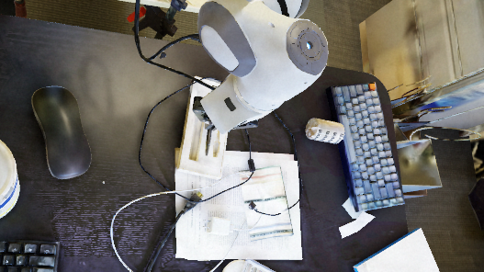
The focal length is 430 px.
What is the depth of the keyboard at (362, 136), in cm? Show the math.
Physical span ≈ 30.2 cm
Edges: (351, 84), (378, 208)
Span in the image = √((378 - 351)² + (208 - 84)²) = 127 px
Depth = focal length · physical span / span in the image = 430 · 30.2 / 127 = 102.3 cm
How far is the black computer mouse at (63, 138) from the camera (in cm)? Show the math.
Physical span ≈ 16.8 cm
Edges: (50, 86), (74, 177)
Span in the image = √((74 - 50)² + (177 - 86)²) = 94 px
Depth = focal length · physical span / span in the image = 430 · 16.8 / 94 = 76.9 cm
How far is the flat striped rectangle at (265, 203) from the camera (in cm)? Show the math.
Physical span ≈ 14.9 cm
Edges: (258, 168), (272, 237)
Span in the image = √((272 - 258)² + (237 - 168)²) = 70 px
Depth = focal length · physical span / span in the image = 430 · 14.9 / 70 = 91.5 cm
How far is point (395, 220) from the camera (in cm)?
105.8
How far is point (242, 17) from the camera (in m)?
0.547
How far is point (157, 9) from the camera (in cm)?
96.9
